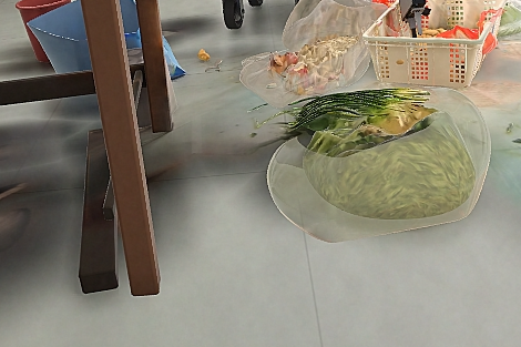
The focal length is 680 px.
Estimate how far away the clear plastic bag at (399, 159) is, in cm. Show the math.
Actual size ≈ 50.7 cm
Opposite edges: (268, 184), (490, 142)
Size in the image = √((490 - 268)² + (184 - 142)²) = 226 px
Distance = focal length × actual size / size in the image = 680 × 50.7 / 226 = 152.5 cm
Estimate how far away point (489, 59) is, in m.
2.25
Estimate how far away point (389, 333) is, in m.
1.20
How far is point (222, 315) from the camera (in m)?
1.31
